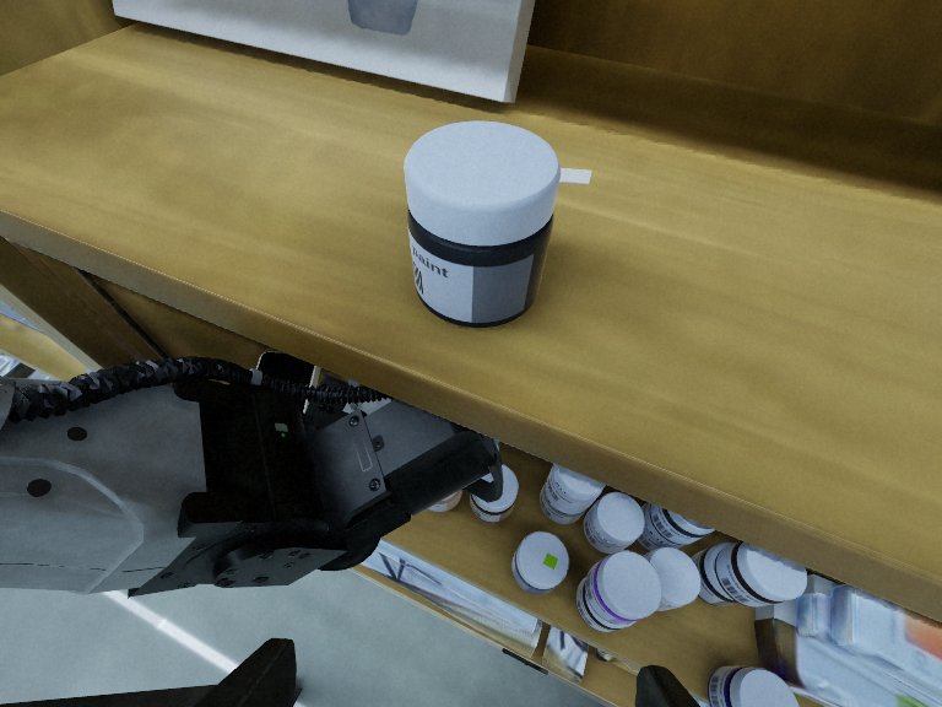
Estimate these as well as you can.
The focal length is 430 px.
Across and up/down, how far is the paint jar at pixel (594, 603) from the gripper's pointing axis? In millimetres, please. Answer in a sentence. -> The in-plane displacement from the gripper axis to the paint jar at pixel (594, 603) amounts to 94 millimetres right and 210 millimetres down.
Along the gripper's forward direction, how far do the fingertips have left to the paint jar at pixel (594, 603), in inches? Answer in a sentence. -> Counting only the direction the gripper points, the paint jar at pixel (594, 603) is ahead of the jaw tips by 8.5 inches.
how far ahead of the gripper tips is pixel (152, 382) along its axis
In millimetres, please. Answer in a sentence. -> Only counting the approach direction, pixel (152, 382) is forward of the fingertip plane by 77 millimetres.
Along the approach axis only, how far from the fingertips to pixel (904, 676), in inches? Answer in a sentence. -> The fingertips would draw even with pixel (904, 676) after a forward move of 7.4 inches.
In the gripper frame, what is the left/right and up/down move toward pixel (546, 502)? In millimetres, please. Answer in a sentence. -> To line the gripper up with pixel (546, 502) in its own frame, it should move 66 millimetres right and 184 millimetres down.
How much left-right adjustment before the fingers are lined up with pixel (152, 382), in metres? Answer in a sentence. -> The arm's lateral step to align the jaws with pixel (152, 382) is 0.117 metres left.
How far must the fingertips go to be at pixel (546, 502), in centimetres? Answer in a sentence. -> Pixel (546, 502) lies roughly 36.7 centimetres from the fingertips.
